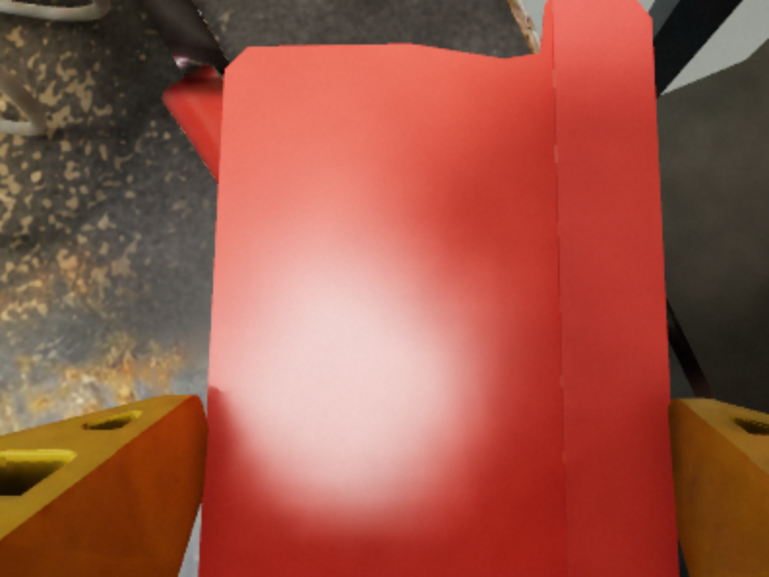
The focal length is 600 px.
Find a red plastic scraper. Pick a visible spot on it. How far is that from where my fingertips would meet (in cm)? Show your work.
Where the fingertips would meet: pixel (432, 425), depth ≈ 9.4 cm
Red plastic scraper: pixel (427, 550), depth ≈ 9.1 cm
Ahead = object depth - fingertip depth = 9.1 - 9.4 = -0.3 cm
Right of the fingertips ≈ -0.1 cm
Down from the fingertips ≈ 1.8 cm
Total distance = √(ahead² + right² + down²) = √((-0.3)² + (-0.1)² + 1.8²) = 1.8 cm
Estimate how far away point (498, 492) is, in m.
0.092
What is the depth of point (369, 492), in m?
0.092
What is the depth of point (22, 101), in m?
0.192
